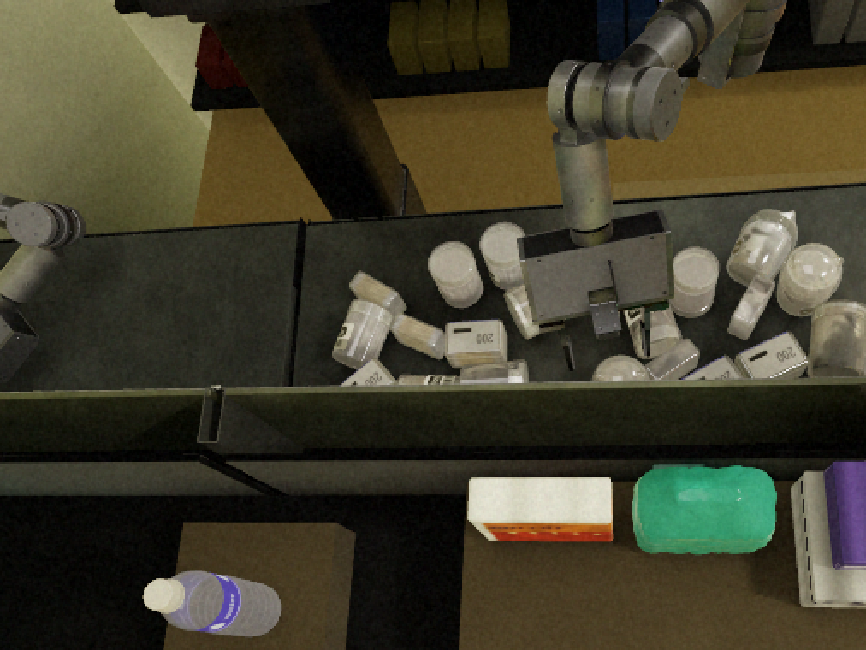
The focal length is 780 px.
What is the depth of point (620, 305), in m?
0.820
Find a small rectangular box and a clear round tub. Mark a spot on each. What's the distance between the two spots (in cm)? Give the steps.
Small rectangular box: pixel (373, 291), depth ≈ 108.2 cm
Clear round tub: pixel (360, 341), depth ≈ 105.2 cm
Gap across the image ≈ 7.3 cm
Depth gap = 108.2 − 105.2 = 3.0 cm
Total distance = √(gap across the image² + depth gap²) = √(7.3² + 3.0²) = 7.9 cm
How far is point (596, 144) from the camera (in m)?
0.695
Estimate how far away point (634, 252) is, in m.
0.775
